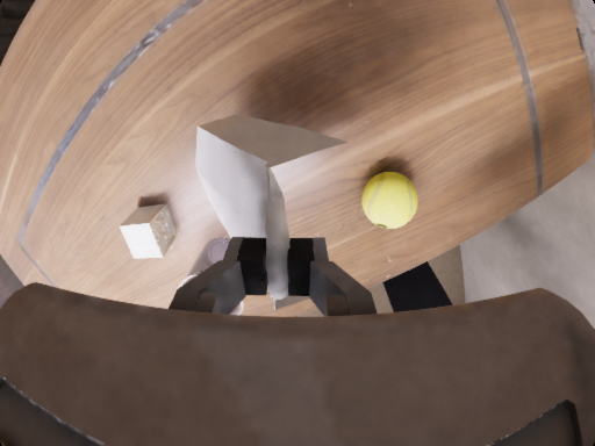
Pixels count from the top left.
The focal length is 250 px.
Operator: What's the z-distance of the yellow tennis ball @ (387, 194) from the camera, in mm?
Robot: 253 mm
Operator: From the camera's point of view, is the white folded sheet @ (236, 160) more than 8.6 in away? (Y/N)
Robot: N
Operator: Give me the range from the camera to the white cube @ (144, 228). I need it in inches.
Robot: 10.9 in
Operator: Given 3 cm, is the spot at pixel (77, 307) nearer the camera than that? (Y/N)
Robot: N
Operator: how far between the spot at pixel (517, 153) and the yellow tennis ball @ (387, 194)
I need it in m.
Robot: 0.257 m
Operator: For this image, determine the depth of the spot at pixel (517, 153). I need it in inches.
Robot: 10.9 in
